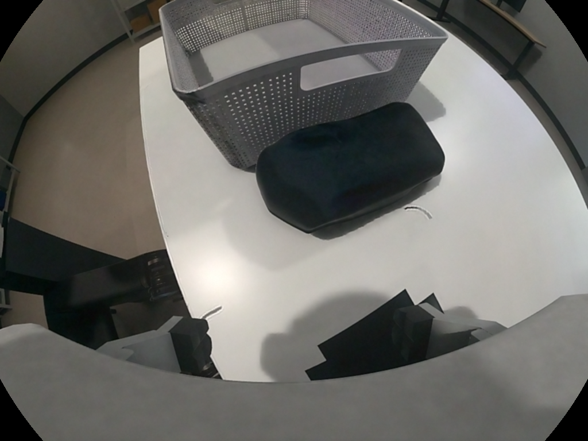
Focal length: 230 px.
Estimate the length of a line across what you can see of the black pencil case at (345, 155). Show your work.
Real span: about 9.6 cm
Endpoints: (334, 120), (366, 214)
Span in the image = sqrt((366 - 334)^2 + (214 - 120)^2) = 99 px
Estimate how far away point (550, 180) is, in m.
0.245
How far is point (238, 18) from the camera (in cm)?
31.0
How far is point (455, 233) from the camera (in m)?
0.219
